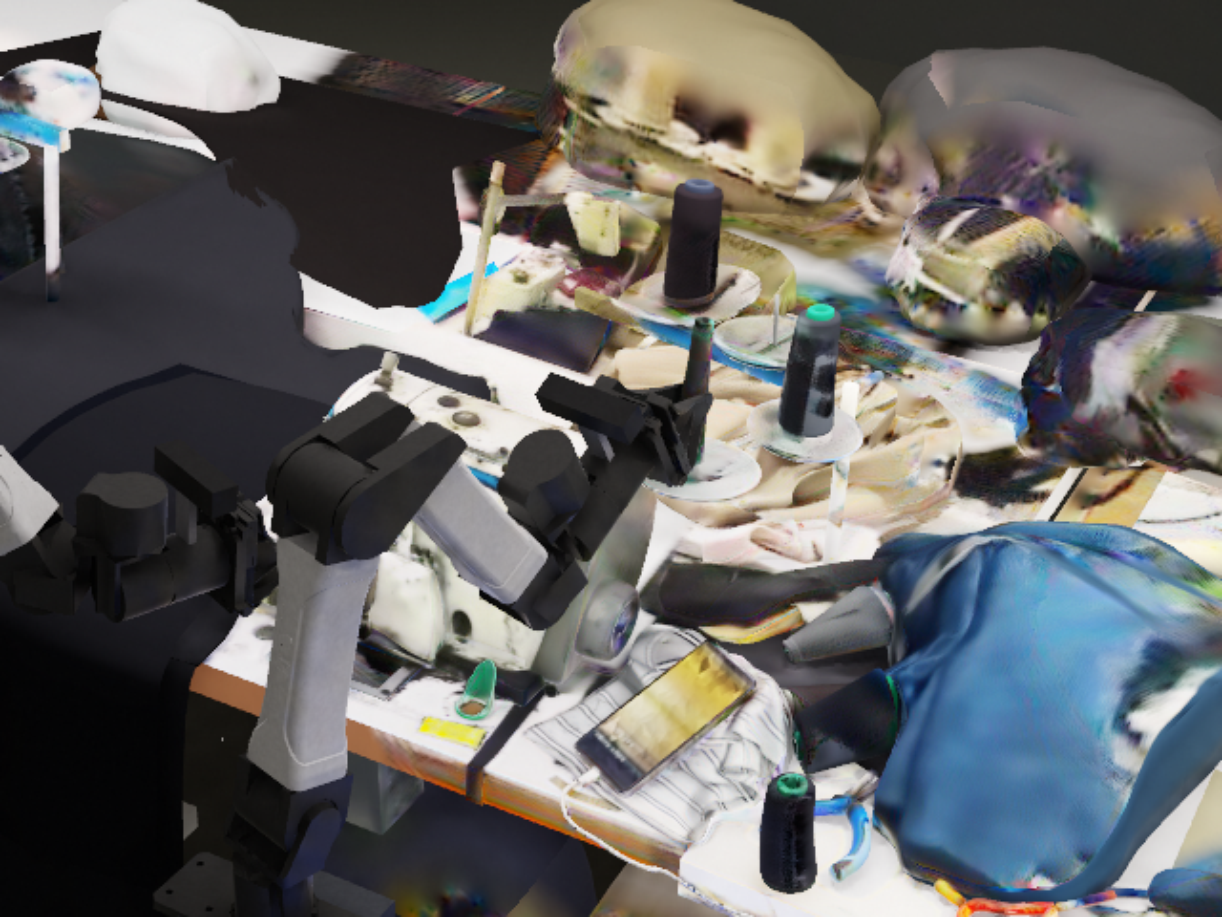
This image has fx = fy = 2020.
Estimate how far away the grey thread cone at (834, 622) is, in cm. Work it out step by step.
Real size ≈ 9.6 cm
Edge pixels: (798, 630), (893, 611)
Apparent size = √((893 - 798)² + (630 - 611)²) = 97 px
Depth = focal length · real size / apparent size = 2020 · 9.6 / 97 = 199.9 cm
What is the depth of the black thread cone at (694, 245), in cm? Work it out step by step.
Real size ≈ 13.5 cm
Edge pixels: (687, 307), (702, 180)
Apparent size = √((702 - 687)² + (307 - 180)²) = 128 px
Depth = focal length · real size / apparent size = 2020 · 13.5 / 128 = 213.0 cm
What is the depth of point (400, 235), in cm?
276.8
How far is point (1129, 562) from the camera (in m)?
2.018
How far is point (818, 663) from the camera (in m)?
1.975
